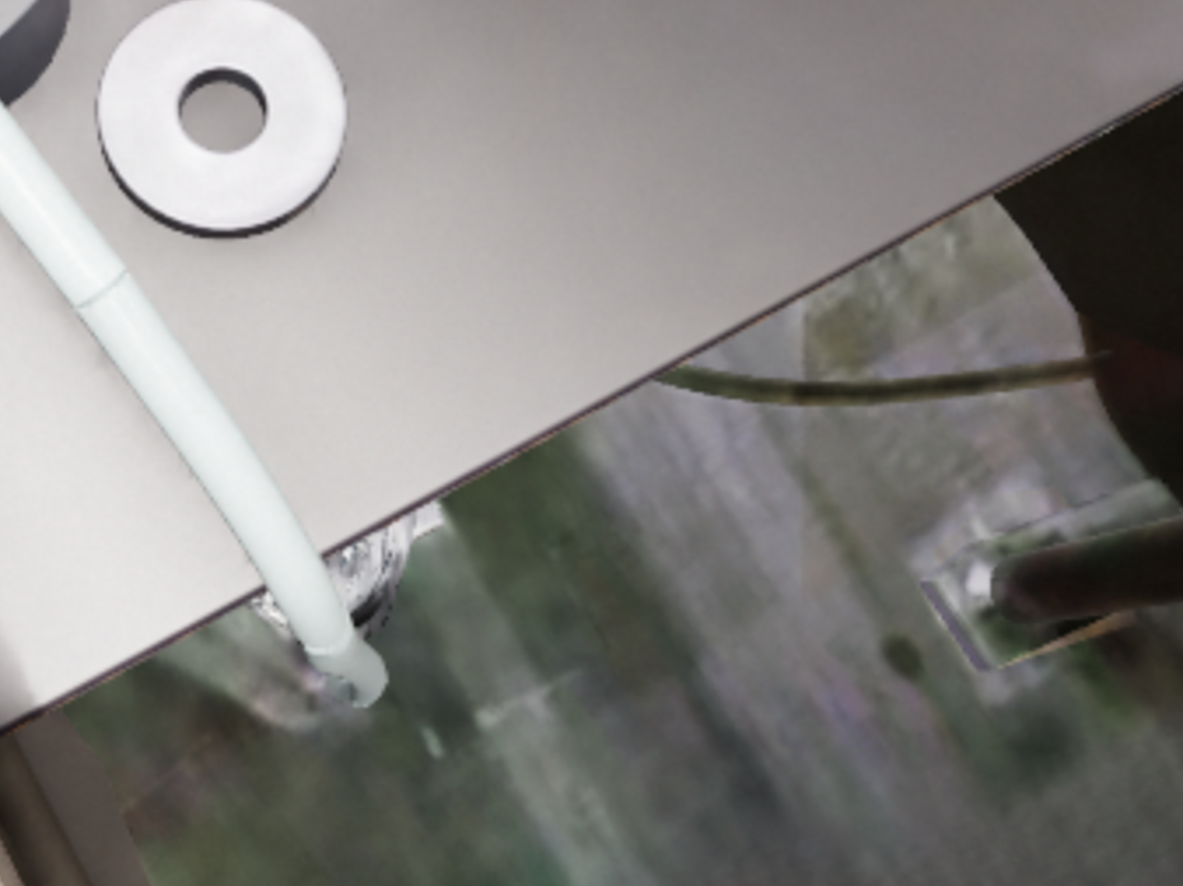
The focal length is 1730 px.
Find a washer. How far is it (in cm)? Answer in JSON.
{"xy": [285, 68], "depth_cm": 13.9}
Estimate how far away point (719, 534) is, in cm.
100.1
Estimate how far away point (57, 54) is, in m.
0.14
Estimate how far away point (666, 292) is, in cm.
14.2
